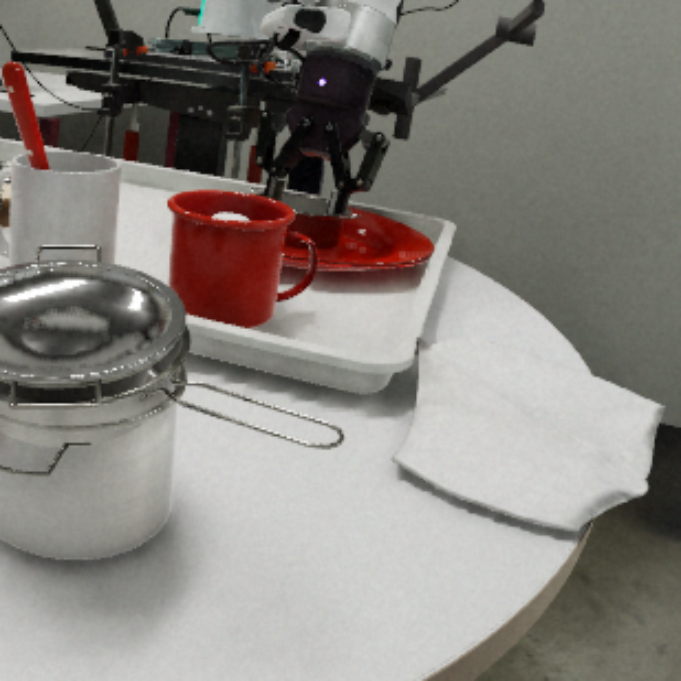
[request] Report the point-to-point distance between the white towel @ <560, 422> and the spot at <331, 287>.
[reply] About 25.9 cm, straight-line.
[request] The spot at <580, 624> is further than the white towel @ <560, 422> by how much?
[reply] By about 89.4 cm.
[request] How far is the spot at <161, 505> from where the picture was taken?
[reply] The depth is 31.0 cm.
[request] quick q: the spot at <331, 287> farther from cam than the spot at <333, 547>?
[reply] Yes
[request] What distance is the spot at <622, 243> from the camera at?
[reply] 209.6 cm or so.
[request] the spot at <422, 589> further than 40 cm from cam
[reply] No
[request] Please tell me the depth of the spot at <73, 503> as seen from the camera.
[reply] 27.5 cm.
